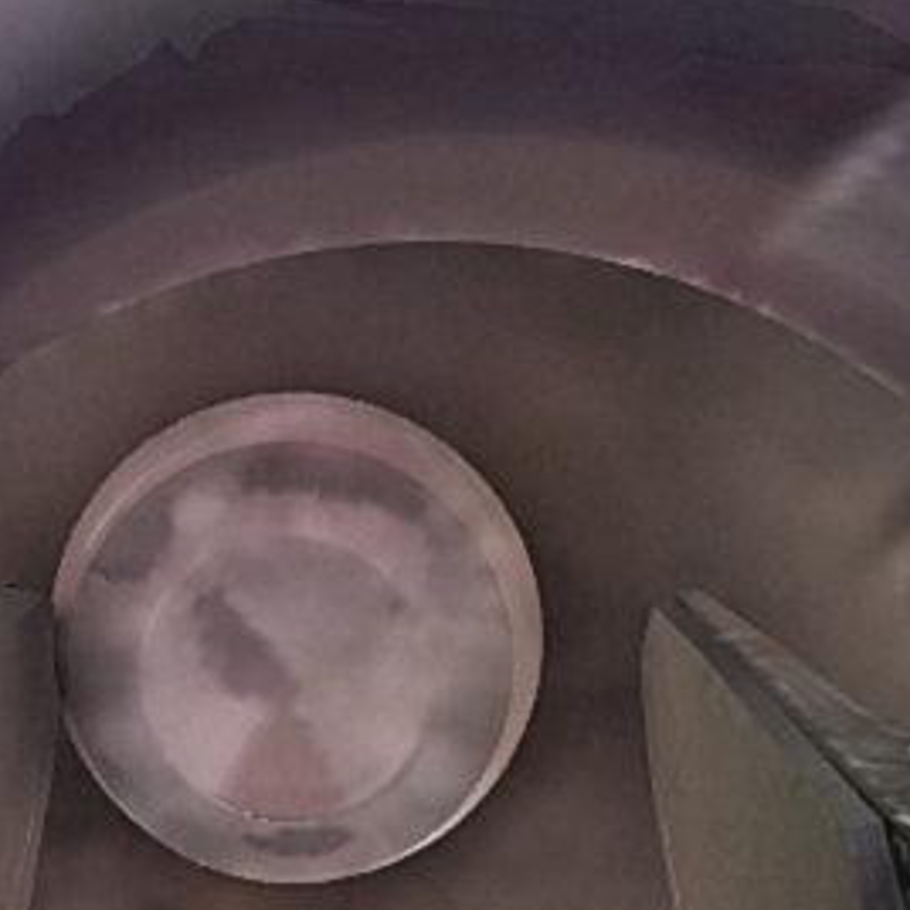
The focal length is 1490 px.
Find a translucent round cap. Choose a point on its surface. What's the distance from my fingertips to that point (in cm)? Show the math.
Where the fingertips would meet: at (341, 581), depth: about 14.4 cm
Translucent round cap: at (331, 616), depth: about 13.2 cm
Ahead = object depth - fingertip depth = 13.2 - 14.4 = -1.2 cm
Right of the fingertips: about -0.1 cm
Down from the fingertips: about 0.3 cm
Straight-line distance = sqrt(ahead^2 + right^2 + down^2) = sqrt((-1.2)^2 + (-0.1)^2 + 0.3^2) = 1.2 cm
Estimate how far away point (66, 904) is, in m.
0.159
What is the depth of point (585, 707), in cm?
15.5
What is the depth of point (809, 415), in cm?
15.1
